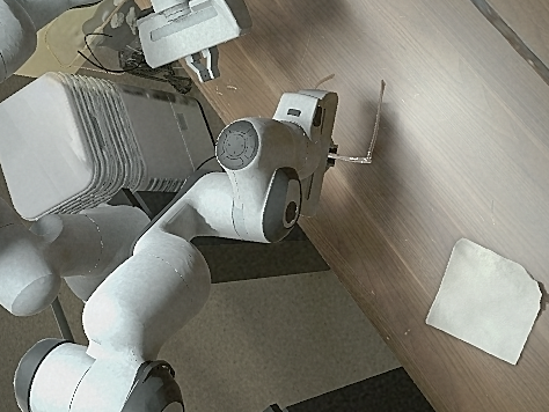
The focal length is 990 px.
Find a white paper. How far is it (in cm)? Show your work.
Position in the image: (500, 291)
Edges: (442, 279), (533, 322)
Apparent span = √((533 − 442)² + (322 − 279)²) = 101 px
True span ≈ 15.3 cm
Depth = focal length × true span / apparent span = 990 × 15.3 / 101 = 150.0 cm
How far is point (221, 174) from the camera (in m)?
1.459
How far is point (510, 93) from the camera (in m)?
1.522
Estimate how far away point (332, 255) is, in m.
1.679
